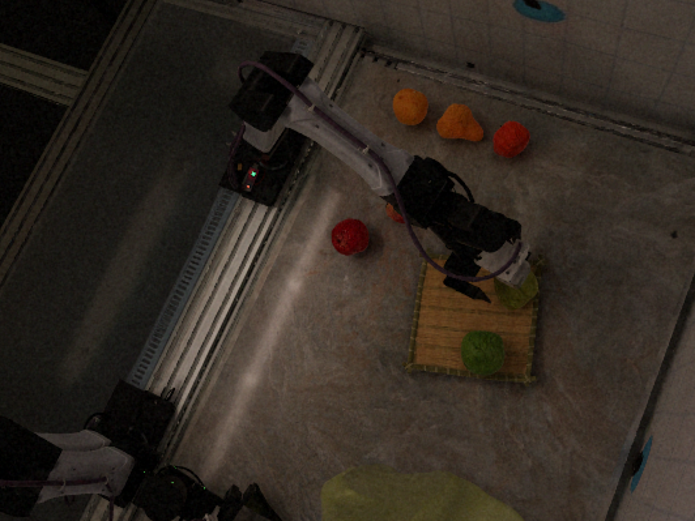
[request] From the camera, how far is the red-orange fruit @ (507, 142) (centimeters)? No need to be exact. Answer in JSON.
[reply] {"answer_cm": 111}
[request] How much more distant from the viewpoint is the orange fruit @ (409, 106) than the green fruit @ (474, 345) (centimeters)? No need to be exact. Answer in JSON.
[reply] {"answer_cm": 16}
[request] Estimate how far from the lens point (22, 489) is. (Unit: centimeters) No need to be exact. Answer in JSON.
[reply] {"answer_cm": 83}
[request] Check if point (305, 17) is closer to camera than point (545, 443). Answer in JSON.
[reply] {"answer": false}
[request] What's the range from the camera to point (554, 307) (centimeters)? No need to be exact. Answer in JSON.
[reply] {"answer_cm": 107}
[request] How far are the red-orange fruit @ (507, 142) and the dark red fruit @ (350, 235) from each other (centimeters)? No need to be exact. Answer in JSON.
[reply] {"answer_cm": 32}
